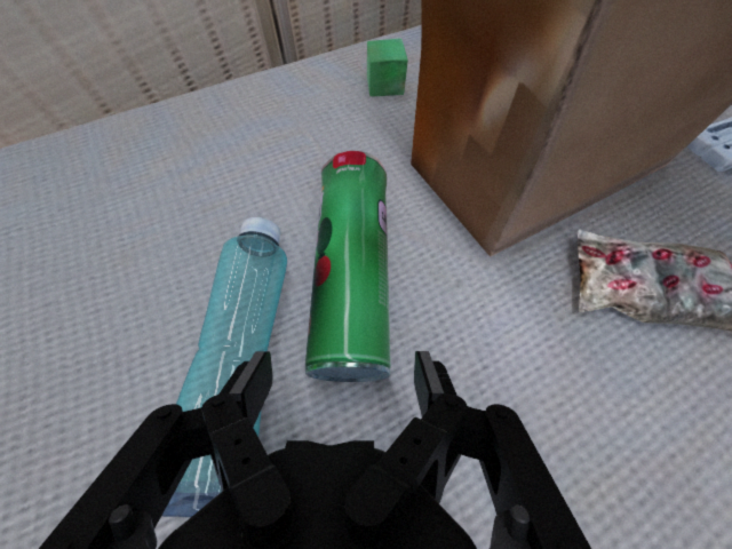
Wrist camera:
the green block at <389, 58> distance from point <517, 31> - 270 mm.
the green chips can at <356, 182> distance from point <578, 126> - 173 mm.
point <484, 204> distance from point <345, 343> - 192 mm.
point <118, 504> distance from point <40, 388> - 285 mm.
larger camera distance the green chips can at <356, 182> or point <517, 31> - The green chips can at <356, 182>.
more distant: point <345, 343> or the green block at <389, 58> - The green block at <389, 58>.
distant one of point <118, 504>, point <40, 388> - Point <40, 388>.
